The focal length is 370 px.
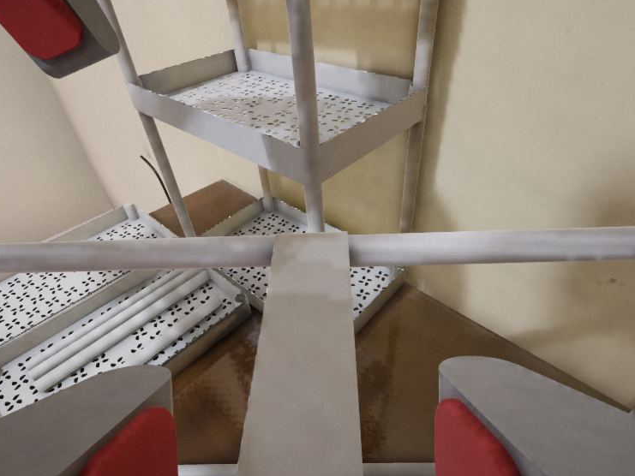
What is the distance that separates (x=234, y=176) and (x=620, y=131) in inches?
27.63

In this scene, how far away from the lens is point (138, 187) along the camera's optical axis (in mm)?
1513

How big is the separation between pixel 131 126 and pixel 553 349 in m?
1.245

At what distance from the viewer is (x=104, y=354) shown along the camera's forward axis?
52.0cm

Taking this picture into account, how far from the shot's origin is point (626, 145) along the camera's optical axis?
308mm

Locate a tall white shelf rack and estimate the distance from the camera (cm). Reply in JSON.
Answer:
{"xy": [210, 71], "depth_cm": 54.9}

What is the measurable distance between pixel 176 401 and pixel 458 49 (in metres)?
0.507

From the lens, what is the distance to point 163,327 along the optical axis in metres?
0.545

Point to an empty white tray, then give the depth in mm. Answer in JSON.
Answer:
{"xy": [48, 294], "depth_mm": 610}

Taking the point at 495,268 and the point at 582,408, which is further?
the point at 495,268

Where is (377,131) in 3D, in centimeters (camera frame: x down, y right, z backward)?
(-10.1, 5.7, -35.5)

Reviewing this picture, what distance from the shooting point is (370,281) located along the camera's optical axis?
589mm

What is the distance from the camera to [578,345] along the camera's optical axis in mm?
433

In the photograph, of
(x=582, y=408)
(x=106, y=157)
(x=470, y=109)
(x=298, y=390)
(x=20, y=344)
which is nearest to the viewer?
(x=582, y=408)

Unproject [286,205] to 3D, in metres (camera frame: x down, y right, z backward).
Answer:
(-0.063, -0.059, -0.715)

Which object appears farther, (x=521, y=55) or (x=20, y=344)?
(x=20, y=344)

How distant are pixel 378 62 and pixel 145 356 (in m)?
0.473

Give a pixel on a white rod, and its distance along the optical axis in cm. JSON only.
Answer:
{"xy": [170, 336], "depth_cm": 51.6}

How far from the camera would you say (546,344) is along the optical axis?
18.34 inches

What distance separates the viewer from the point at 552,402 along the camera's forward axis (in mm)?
66
